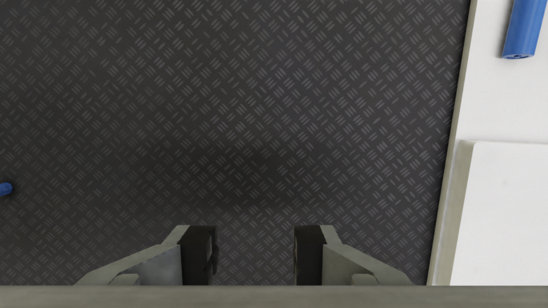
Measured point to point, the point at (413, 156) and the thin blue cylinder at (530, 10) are 101 mm apart.
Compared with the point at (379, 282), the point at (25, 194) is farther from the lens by 123 mm.
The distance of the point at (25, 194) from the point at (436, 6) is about 306 mm.
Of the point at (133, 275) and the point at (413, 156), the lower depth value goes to the point at (133, 275).
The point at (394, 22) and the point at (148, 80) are 164 mm apart.
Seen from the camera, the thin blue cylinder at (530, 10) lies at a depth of 147 mm.
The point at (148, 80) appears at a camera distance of 173 mm.
